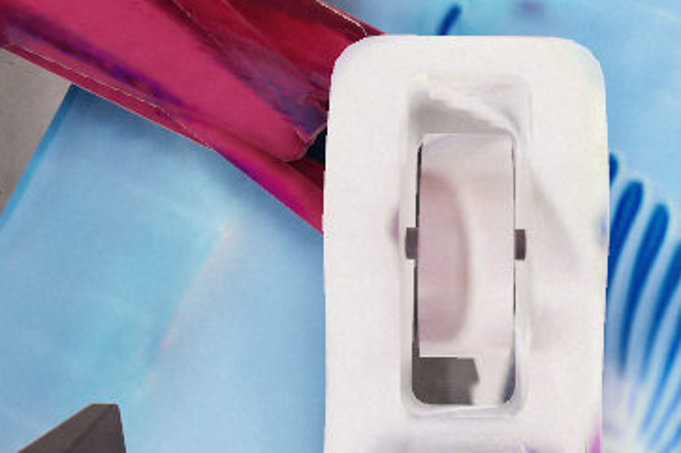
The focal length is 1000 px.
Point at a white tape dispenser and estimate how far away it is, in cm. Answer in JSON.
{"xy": [516, 326], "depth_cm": 20.3}
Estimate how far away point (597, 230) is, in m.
0.172
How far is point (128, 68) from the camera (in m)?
0.205
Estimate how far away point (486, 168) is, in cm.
17.3
